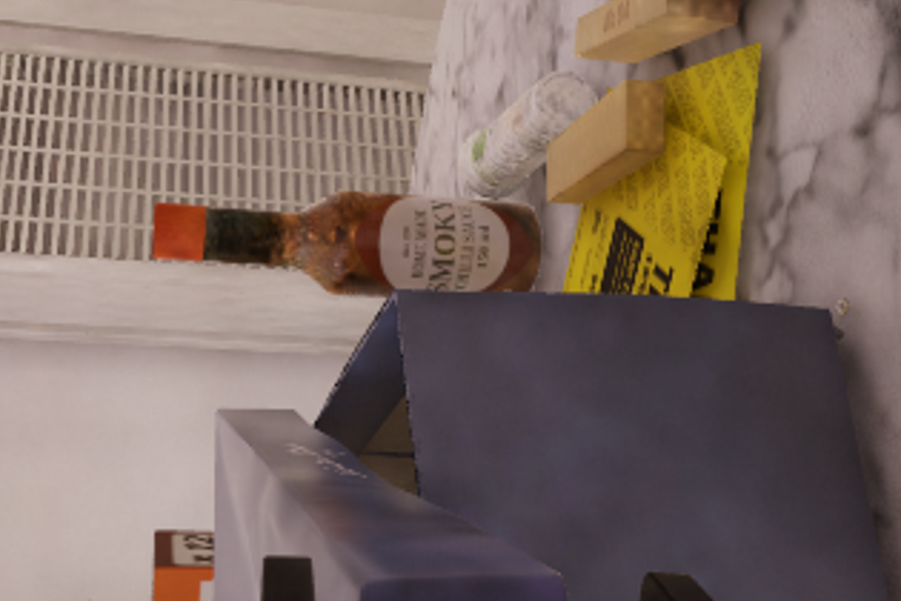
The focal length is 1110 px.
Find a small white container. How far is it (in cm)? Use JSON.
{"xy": [542, 121], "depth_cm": 45.4}
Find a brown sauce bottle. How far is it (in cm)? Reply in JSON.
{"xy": [421, 236], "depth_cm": 50.3}
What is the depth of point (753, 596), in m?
0.257
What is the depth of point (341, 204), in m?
0.502
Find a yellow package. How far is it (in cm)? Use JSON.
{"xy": [659, 256], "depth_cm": 38.9}
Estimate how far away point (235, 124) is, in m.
1.506
